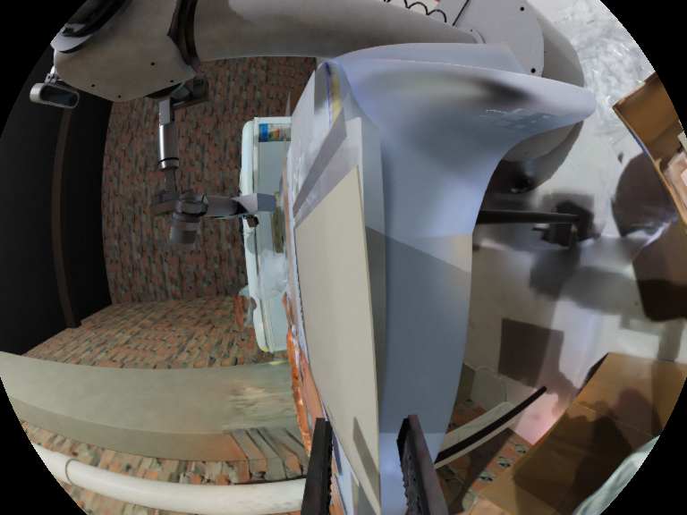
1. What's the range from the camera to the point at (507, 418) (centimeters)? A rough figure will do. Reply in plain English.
The point at (507, 418) sits about 48 centimetres away.
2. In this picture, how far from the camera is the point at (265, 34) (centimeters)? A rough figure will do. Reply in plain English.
Roughly 30 centimetres.
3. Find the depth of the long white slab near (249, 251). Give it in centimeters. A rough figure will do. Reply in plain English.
Approximately 97 centimetres.
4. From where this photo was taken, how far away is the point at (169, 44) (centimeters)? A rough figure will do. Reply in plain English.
Close to 23 centimetres.
